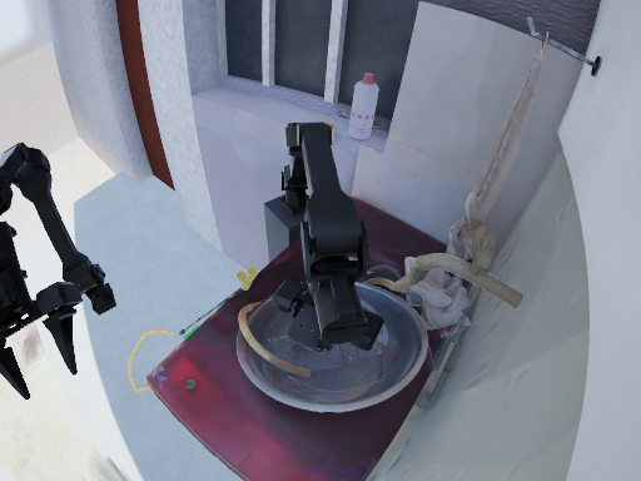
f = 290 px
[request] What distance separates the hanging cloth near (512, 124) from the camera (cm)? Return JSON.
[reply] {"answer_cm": 39.5}
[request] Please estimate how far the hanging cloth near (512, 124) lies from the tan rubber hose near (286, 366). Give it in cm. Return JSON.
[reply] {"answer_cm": 58.8}
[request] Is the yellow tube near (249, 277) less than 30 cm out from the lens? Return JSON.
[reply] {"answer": false}
